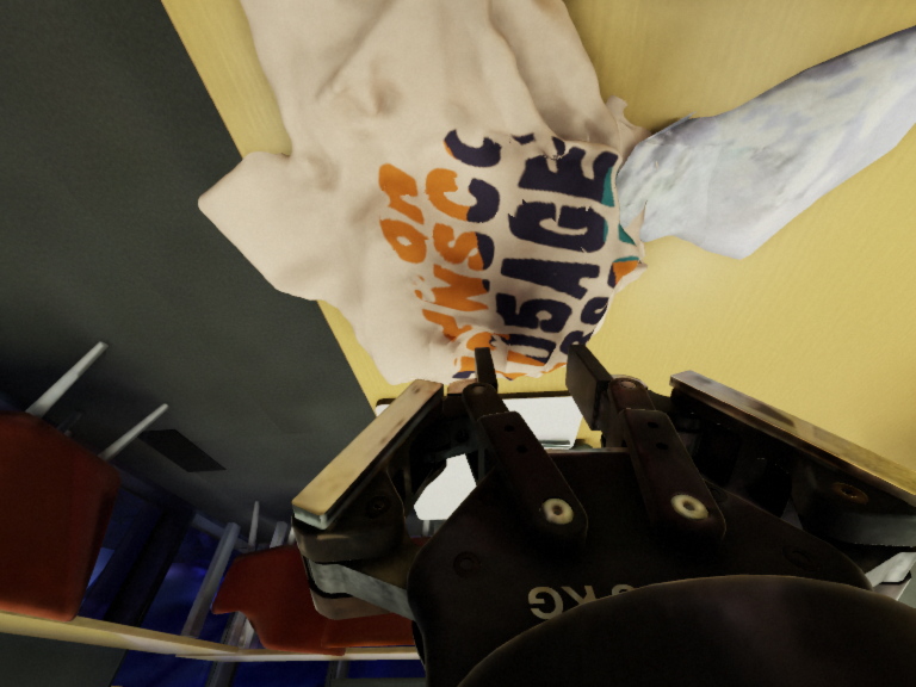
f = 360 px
closest to claw, point x=211, y=33 or the mottled cloth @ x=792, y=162: The mottled cloth.
point x=896, y=317 left-right relation to gripper: Right.
point x=514, y=350 lateral displacement relative to the gripper: 0.6 centimetres left.
end effector approach offset of point x=514, y=350: 0.8 centimetres.
remaining gripper advance to point x=896, y=317: 10.6 centimetres.
